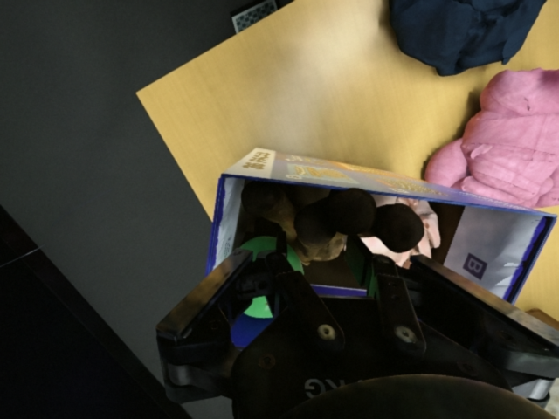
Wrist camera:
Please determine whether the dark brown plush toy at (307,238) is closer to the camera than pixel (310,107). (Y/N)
Y.
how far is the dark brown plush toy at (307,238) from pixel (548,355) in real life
110mm.
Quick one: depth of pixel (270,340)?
75mm.
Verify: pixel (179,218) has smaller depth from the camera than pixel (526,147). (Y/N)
N.
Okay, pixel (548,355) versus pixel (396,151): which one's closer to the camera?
Pixel (548,355).
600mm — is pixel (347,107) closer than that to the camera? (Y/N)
Y.
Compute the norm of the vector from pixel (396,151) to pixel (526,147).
145mm.
